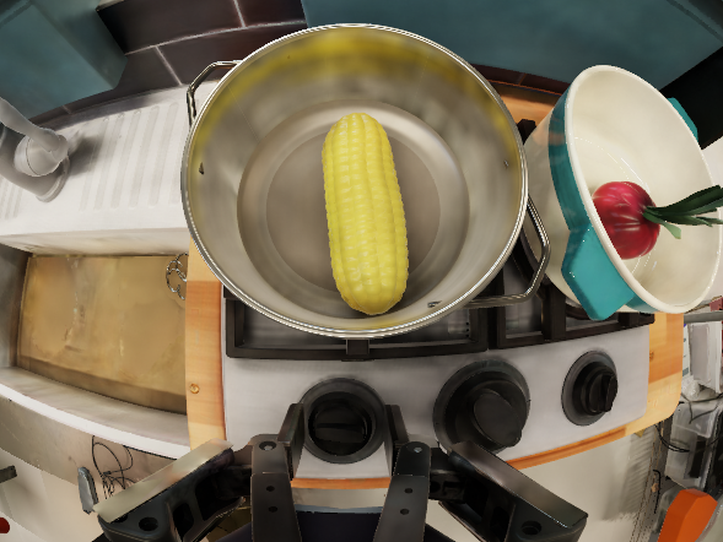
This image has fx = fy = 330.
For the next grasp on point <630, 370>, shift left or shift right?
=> Right
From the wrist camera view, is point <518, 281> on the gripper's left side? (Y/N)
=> N
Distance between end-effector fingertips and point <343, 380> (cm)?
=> ~2.3 cm
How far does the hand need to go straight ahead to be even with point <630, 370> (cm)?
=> ~1.2 cm
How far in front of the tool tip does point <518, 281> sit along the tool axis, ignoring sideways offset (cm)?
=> ~2.5 cm
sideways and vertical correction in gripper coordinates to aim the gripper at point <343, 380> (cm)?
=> Left: 0.1 cm, up: 1.9 cm
